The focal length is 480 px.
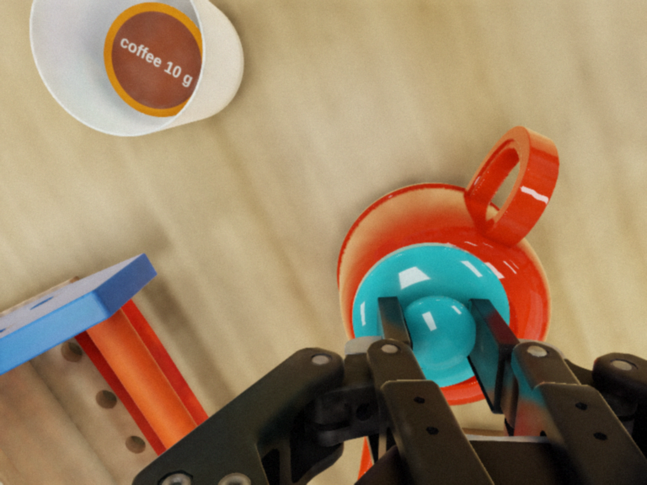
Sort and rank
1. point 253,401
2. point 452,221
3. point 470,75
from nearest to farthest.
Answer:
point 253,401 → point 452,221 → point 470,75

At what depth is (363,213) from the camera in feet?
0.90

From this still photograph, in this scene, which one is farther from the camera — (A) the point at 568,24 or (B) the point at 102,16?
(A) the point at 568,24

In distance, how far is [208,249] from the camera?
30.1cm

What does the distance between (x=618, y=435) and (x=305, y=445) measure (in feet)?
0.23

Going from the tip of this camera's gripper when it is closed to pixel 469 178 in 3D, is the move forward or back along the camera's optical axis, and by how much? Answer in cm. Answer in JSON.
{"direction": "forward", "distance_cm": 10.9}

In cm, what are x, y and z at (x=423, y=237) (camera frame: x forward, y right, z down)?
(21.0, 4.4, -0.2)

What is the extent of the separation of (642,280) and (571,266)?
44 millimetres

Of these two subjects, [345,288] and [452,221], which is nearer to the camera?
[452,221]

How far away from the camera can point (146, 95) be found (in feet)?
0.74

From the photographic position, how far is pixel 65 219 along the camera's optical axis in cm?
30.1

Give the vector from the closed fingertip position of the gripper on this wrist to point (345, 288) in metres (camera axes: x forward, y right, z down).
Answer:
(0.064, -0.028, -0.006)

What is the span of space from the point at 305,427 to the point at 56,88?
17.4cm

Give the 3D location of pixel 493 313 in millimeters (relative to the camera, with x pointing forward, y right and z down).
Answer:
(152, 54, 23)

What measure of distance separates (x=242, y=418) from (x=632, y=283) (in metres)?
0.28

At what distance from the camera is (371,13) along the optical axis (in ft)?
0.84

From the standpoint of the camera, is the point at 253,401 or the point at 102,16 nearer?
the point at 253,401

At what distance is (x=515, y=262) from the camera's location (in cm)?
20.8

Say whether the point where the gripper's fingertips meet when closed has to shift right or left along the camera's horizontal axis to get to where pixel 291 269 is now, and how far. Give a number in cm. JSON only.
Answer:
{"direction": "left", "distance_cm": 5.9}

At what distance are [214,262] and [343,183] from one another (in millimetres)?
96

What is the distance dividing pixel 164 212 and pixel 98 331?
0.09 meters

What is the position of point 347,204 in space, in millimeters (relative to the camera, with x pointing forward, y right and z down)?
(287, 14, -23)

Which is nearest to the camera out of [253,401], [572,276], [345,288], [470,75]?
[253,401]

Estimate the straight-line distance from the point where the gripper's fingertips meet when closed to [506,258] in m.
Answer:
0.06

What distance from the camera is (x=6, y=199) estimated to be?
30.0 cm

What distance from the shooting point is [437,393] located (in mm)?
97

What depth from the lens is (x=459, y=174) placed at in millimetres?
278
